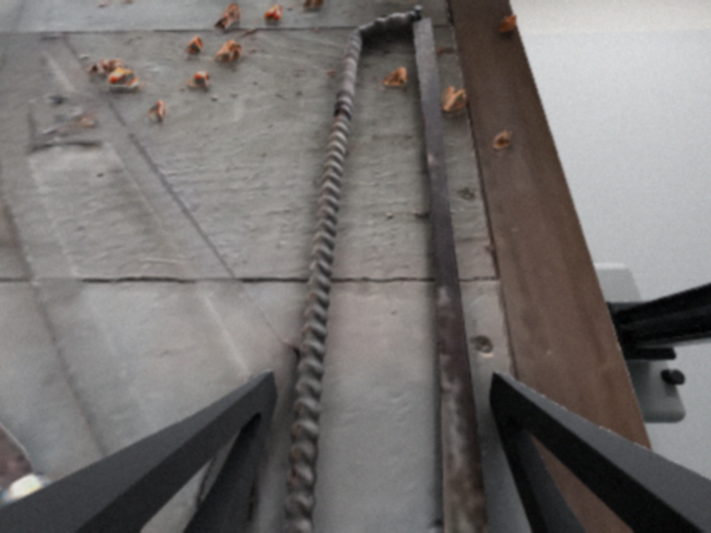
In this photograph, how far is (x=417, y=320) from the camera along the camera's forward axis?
0.122 metres

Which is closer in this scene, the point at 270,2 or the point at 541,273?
the point at 541,273

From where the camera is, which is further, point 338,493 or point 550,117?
point 550,117

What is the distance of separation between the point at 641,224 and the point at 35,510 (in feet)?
5.508

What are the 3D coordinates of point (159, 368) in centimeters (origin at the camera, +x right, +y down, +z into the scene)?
(-8.2, 4.3, 12.4)

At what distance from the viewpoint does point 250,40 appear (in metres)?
0.210

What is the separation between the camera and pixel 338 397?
0.370 feet

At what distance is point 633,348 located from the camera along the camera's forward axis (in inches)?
26.52

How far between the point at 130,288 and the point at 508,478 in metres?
0.180

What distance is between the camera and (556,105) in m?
1.401

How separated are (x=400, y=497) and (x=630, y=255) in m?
1.476

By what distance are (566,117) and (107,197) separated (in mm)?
1874

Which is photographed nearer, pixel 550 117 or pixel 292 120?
pixel 292 120

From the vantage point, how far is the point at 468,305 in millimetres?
122

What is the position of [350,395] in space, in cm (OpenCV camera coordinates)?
(-0.1, 5.2, 11.3)

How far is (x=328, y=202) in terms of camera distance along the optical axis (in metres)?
0.135

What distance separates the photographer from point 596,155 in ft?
4.135
